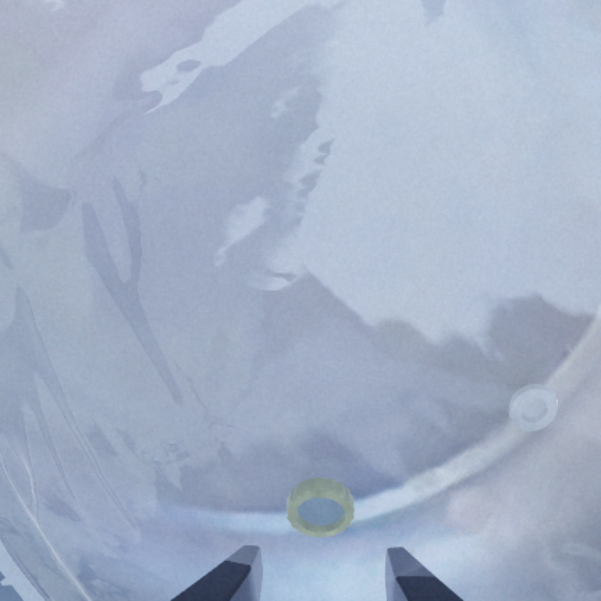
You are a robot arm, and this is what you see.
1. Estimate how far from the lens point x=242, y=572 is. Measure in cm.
8.0 centimetres
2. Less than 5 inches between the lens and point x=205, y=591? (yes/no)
yes
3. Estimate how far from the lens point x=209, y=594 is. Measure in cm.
7.0 centimetres
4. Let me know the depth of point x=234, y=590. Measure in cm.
7.3 centimetres
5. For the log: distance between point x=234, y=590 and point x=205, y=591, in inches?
0.2 inches
